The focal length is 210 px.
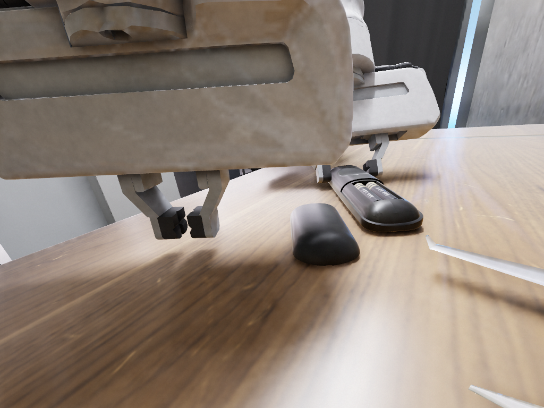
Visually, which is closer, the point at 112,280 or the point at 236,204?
the point at 112,280

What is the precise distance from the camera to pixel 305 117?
0.325 feet

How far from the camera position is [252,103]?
0.10m

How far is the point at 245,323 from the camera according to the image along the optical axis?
9.1cm

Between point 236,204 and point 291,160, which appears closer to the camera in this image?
point 291,160

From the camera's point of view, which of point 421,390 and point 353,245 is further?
point 353,245

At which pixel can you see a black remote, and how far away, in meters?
[383,212], 0.142 meters

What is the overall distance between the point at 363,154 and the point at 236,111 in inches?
14.46

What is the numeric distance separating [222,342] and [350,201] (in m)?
0.14

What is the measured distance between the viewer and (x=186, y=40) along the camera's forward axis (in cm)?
9.0

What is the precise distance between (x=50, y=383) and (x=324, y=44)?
0.548ft

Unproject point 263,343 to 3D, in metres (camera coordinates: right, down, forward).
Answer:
(-0.003, 0.055, 0.082)

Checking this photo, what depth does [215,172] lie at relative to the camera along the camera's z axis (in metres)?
0.12

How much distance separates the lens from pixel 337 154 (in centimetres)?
10.6

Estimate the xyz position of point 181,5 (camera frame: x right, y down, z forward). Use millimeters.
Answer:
(-37, -82, 86)

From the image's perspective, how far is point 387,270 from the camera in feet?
0.37

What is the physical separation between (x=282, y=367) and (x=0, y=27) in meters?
0.18

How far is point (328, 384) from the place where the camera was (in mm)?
67

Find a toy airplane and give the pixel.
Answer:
[499, 264]
